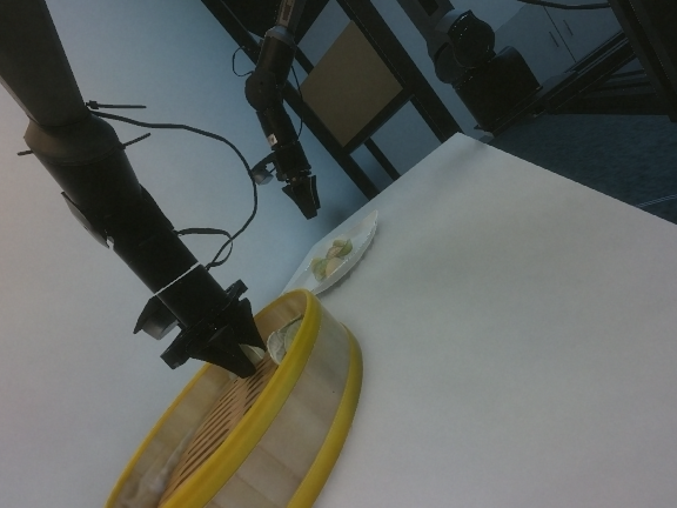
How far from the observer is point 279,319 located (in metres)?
0.383

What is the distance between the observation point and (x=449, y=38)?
430 millimetres

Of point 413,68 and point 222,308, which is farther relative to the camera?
point 413,68

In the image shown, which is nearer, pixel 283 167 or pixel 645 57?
pixel 645 57

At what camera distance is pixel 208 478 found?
0.148 meters

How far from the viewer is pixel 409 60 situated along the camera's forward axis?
4.151 ft

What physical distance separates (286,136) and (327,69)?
1.176 m

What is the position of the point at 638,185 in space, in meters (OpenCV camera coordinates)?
(1.249, -0.291, 1.228)

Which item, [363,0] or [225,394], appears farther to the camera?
[363,0]

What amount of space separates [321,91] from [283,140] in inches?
46.12

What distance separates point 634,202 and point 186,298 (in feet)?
5.371

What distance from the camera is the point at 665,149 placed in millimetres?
1281

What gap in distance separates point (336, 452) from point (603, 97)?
0.545 meters

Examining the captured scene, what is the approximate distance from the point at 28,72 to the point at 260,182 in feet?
1.213

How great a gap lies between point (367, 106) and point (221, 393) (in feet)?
4.863

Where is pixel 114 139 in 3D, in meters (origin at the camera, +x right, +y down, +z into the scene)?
(-0.187, -0.094, 0.205)

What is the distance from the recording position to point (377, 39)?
1.249m

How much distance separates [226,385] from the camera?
374mm

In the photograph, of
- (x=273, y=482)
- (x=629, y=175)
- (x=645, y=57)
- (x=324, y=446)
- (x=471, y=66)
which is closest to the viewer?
(x=273, y=482)

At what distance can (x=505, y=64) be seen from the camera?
1.472ft

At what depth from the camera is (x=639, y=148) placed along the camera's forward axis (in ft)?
4.583

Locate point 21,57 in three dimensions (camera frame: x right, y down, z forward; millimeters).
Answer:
(-188, -115, 142)

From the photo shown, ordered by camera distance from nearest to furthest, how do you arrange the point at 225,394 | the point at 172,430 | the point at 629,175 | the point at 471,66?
the point at 172,430
the point at 225,394
the point at 471,66
the point at 629,175
